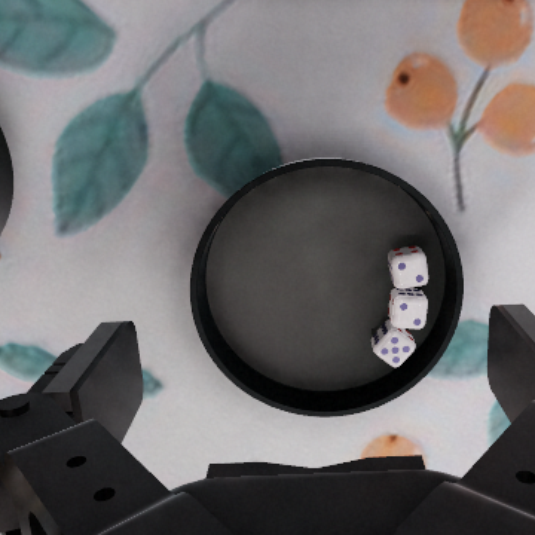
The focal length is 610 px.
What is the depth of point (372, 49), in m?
0.179
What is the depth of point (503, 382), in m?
0.137
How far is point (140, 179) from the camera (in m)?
0.190
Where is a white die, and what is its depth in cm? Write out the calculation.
Pixel: (390, 341)
Edges: (377, 330), (408, 356)
Size in pixels = √((408 - 377)² + (356 - 330)²) = 40 px
Real size ≈ 1.3 cm
Depth = focal length × real size / size in pixels = 610 × 1.3 / 40 = 19.8 cm
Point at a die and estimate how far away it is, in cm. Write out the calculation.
Pixel: (400, 271)
Edges: (405, 246), (410, 286)
Size in pixels = √((410 - 405)² + (286 - 246)²) = 40 px
Real size ≈ 1.3 cm
Depth = focal length × real size / size in pixels = 610 × 1.3 / 40 = 19.8 cm
